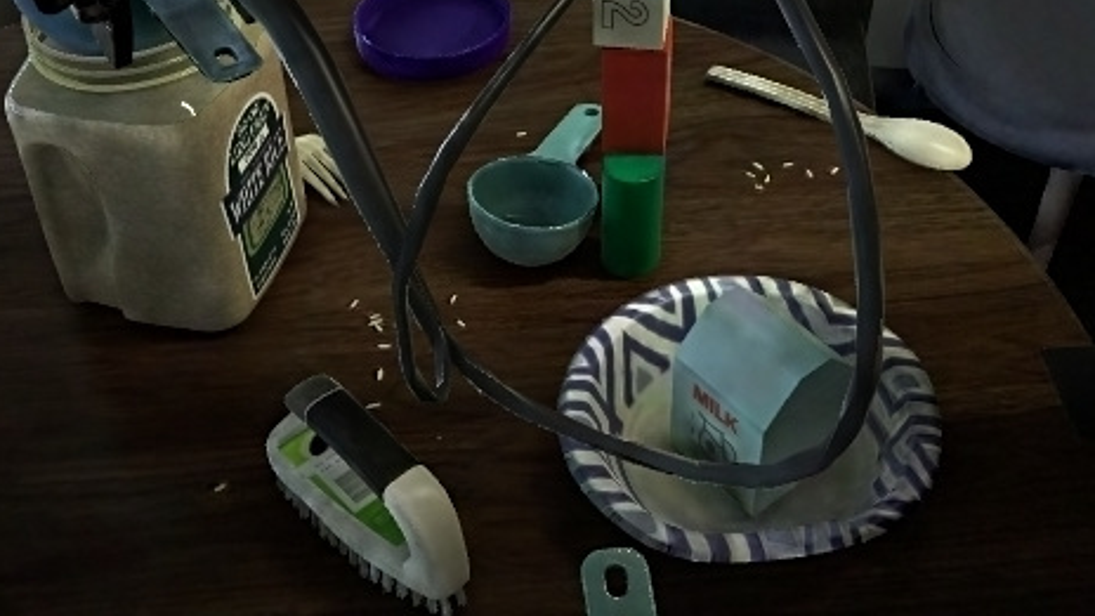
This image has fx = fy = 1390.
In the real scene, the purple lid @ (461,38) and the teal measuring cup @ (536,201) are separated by 16.3 centimetres, point to point.
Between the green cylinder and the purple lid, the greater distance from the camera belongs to the purple lid.
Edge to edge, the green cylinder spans 2.7 centimetres.
